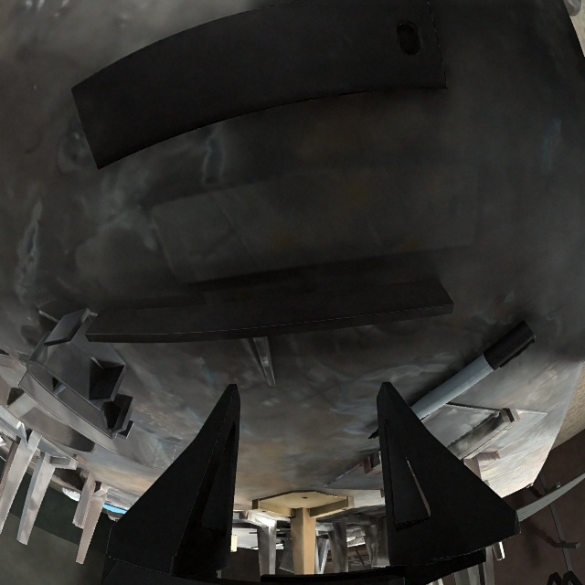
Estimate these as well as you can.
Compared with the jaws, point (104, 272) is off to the left.
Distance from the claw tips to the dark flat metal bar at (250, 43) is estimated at 5.5 in.
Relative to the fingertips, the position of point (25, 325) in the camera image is higher.
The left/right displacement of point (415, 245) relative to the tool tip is 2.1 in to the right.
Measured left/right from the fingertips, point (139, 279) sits 3.6 in to the left.
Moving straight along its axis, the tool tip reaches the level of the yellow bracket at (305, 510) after 0.8 in.
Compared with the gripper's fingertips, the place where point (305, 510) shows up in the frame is lower.
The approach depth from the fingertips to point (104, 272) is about 2.1 in.
